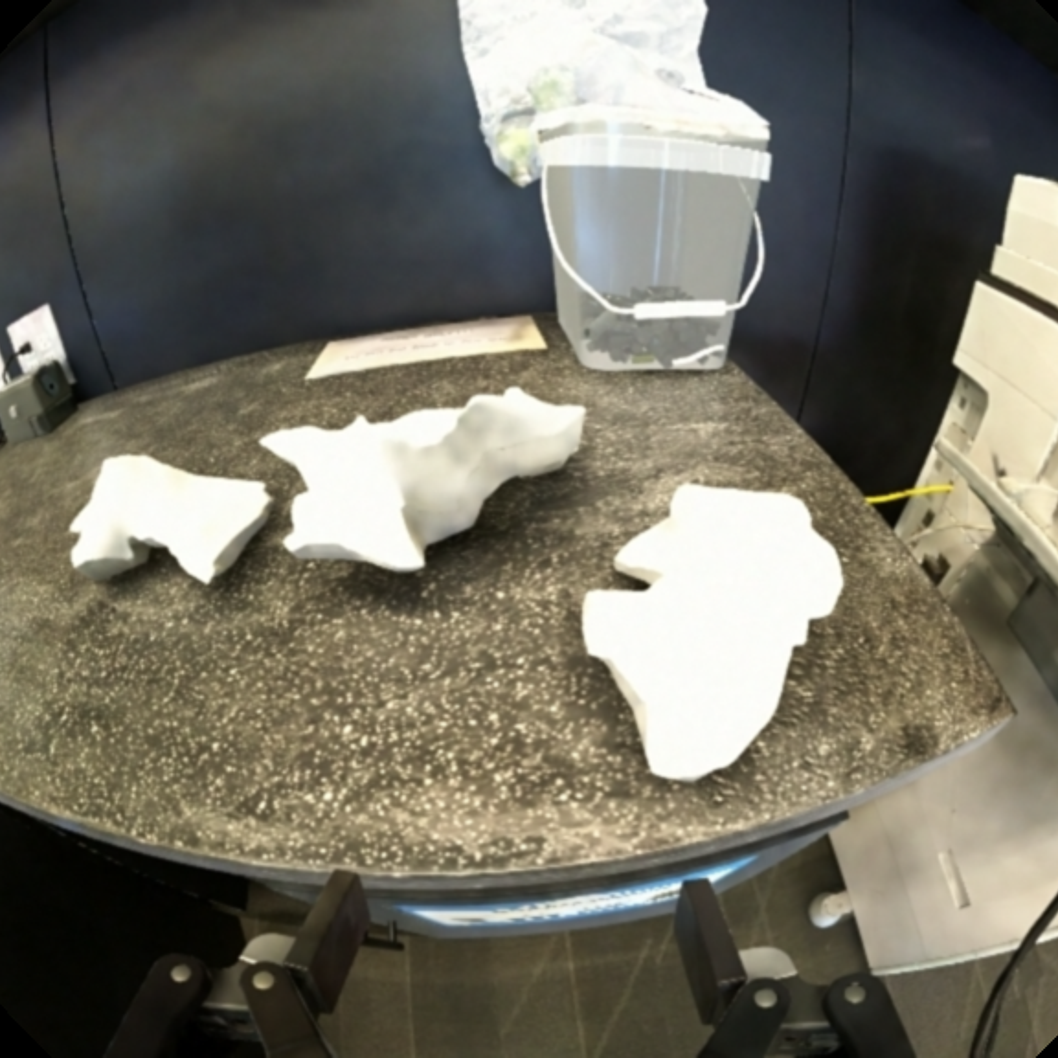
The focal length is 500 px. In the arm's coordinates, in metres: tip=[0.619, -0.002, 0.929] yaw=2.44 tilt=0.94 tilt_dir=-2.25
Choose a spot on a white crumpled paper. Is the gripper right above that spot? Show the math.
White crumpled paper: at (722, 627)
Spot straight below the gripper: (552, 943)
Offset right in the picture ≈ 0.071 m
Offset up in the picture ≈ 0.080 m
Picture right, in the arm's axes = (cos(yaw), sin(yaw)) = (cos(2.44), sin(2.44)) = (-0.764, 0.645)
Picture up, in the arm's axes = (-sin(yaw), cos(yaw)) = (-0.645, -0.764)
Move = offset right · picture right + offset up · picture up = 0.071 · (-0.764, 0.645) + 0.080 · (-0.645, -0.764) = (-0.106, -0.015) m
New position = tip + move = (0.619, -0.002) + (-0.106, -0.015) = (0.513, -0.017) m
Distance to move = √((-0.106)² + (-0.015)²) = 0.107 m
Lined up (within 0.02 m)? 0.107 ≥ 0.02, so no
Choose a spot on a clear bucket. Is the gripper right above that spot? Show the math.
Clear bucket: at (649, 256)
Spot straight below the gripper: (552, 943)
Offset right in the picture ≈ 0.099 m
Offset up in the picture ≈ 0.414 m
Picture right, in the arm's axes = (cos(yaw), sin(yaw)) = (cos(2.44), sin(2.44)) = (-0.764, 0.645)
Picture up, in the arm's axes = (-sin(yaw), cos(yaw)) = (-0.645, -0.764)
Move = offset right · picture right + offset up · picture up = 0.099 · (-0.764, 0.645) + 0.414 · (-0.645, -0.764) = (-0.343, -0.252) m
New position = tip + move = (0.619, -0.002) + (-0.343, -0.252) = (0.276, -0.254) m
Distance to move = √((-0.343)² + (-0.252)²) = 0.426 m
Lined up (within 0.02 m)? 0.426 ≥ 0.02, so no
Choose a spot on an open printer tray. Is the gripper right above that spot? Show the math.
Open printer tray: at (956, 460)
Spot straight below the gripper: (552, 943)
Offset right in the picture ≈ 0.260 m
Offset up in the picture ≈ 0.178 m
Picture right, in the arm's axes = (cos(yaw), sin(yaw)) = (cos(2.44), sin(2.44)) = (-0.764, 0.645)
Picture up, in the arm's axes = (-sin(yaw), cos(yaw)) = (-0.645, -0.764)
Move = offset right · picture right + offset up · picture up = 0.260 · (-0.764, 0.645) + 0.178 · (-0.645, -0.764) = (-0.313, 0.032) m
New position = tip + move = (0.619, -0.002) + (-0.313, 0.032) = (0.306, 0.030) m
Distance to move = √((-0.313)² + 0.032²) = 0.315 m
Lined up (within 0.02 m)? 0.315 ≥ 0.02, so no
